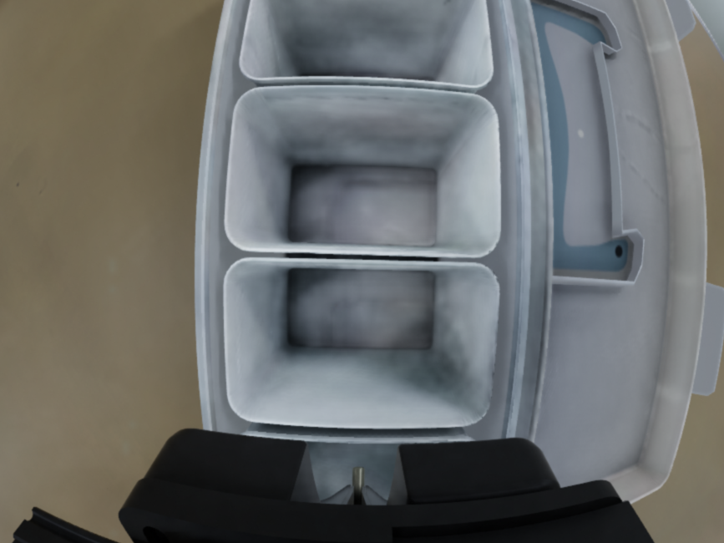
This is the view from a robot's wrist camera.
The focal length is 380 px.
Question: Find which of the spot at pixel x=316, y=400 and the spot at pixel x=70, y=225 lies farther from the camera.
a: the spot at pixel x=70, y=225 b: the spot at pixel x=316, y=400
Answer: a

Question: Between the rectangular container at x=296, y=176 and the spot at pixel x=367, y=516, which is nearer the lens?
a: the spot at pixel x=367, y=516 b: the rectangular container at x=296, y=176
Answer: a

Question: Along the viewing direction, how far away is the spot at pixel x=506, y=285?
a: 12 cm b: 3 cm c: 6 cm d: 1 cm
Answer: a

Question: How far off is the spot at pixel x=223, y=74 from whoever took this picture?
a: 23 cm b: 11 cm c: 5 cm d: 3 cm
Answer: b

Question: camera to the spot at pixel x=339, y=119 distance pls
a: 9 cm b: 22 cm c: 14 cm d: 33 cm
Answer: c

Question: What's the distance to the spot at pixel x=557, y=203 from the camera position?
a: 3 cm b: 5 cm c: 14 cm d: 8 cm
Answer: c

